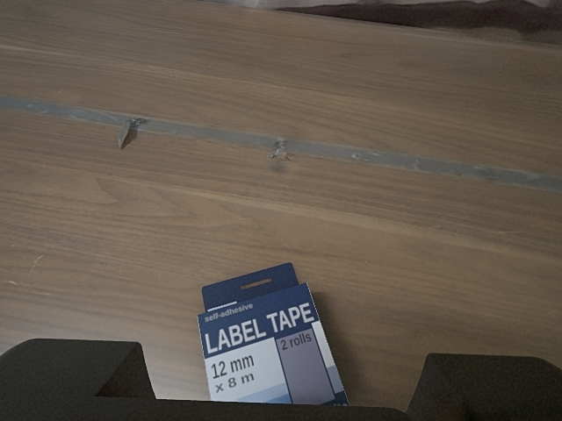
Check the photo: how much farther is point (354, 3) than the label tape box at (265, 318) (centimeters)? Round it. Tell me briefly.
=> 25 cm.
Check the photo: how much farther is point (408, 96) than point (91, 177) (centimeters)? Round it. Tell me briefly.
=> 7 cm.
Check the photo: how much farther is point (403, 0) than point (384, 282) (centimeters)? Round it. Tell me briefly.
=> 18 cm.
What's the z-distance of point (486, 154) from the camera (centimeters)? Round it. Answer in a sentence.
=> Its depth is about 32 cm.
Looking at this photo, what's the depth of point (299, 125) (centimeters)? Round it. Answer in a sentence.
=> Point (299, 125) sits about 34 cm away.
